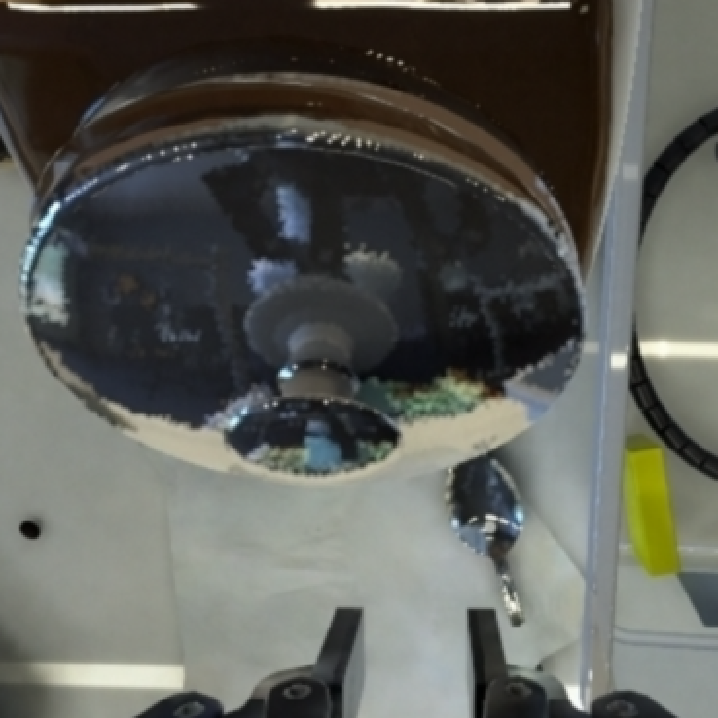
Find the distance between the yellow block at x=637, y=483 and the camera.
27.1 centimeters

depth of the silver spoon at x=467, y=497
30.9 centimeters

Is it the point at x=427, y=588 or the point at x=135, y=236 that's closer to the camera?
The point at x=135, y=236

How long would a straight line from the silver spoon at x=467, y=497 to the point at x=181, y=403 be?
17.7 centimeters

